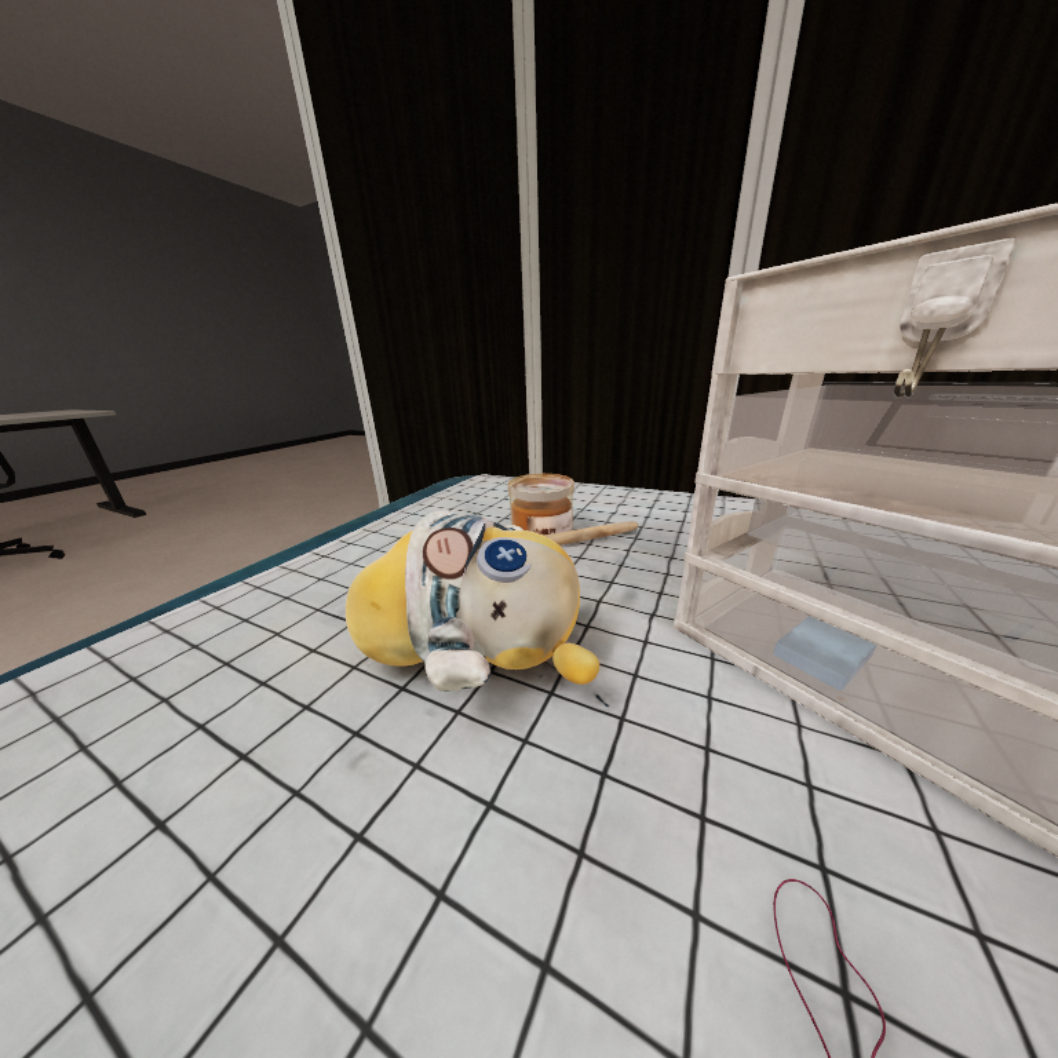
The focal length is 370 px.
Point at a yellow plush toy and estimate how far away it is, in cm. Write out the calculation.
Pixel: (500, 615)
Edge pixels: (346, 606), (579, 594)
Apparent size = sqrt((579 - 346)^2 + (606 - 594)^2) = 233 px
Real size: about 15.5 cm
Distance = focal length * real size / apparent size = 370 * 15.5 / 233 = 24.6 cm
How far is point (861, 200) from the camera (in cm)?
67.8
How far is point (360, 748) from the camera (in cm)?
21.8
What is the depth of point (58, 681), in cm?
27.6
